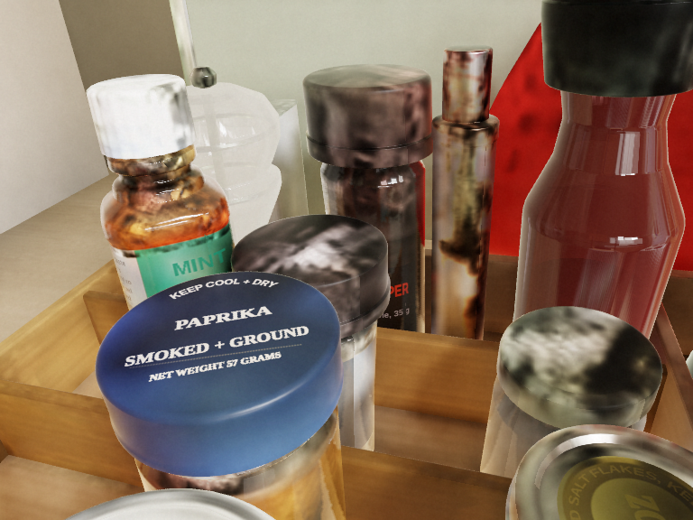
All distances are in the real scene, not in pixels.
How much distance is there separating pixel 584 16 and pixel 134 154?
138 millimetres

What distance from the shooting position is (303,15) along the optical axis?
337 mm

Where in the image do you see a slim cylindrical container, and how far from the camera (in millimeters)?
(457, 215), 198 millimeters

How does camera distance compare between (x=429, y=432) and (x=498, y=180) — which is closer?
(x=429, y=432)

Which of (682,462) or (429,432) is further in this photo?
(429,432)

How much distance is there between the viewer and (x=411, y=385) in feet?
0.736

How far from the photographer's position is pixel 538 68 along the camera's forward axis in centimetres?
26.5

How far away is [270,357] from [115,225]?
8.4cm

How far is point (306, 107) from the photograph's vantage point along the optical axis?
0.208 metres

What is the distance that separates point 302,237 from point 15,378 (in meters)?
0.145

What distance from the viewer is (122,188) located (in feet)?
0.539

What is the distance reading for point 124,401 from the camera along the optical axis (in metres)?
0.096

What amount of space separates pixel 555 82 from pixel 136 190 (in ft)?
0.455

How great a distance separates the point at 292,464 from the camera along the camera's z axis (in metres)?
0.108

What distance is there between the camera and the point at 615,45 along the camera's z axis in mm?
154

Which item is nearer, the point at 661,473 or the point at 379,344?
the point at 661,473

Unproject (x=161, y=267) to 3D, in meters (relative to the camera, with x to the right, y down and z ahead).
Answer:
(-0.058, 0.002, 0.166)

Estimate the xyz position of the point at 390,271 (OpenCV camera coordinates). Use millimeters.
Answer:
(19, 5, 225)
